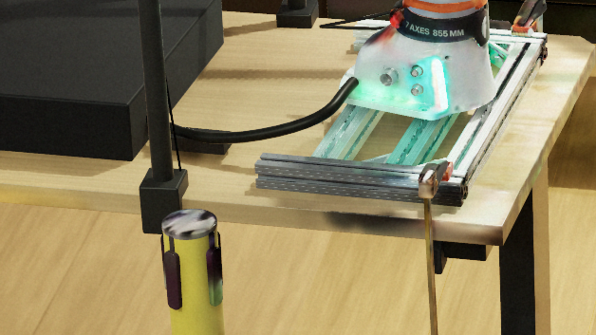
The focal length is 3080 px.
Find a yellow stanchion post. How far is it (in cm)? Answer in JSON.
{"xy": [197, 230], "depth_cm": 358.6}
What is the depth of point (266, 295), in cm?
548.1
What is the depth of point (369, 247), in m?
5.631
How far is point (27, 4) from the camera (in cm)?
465.3
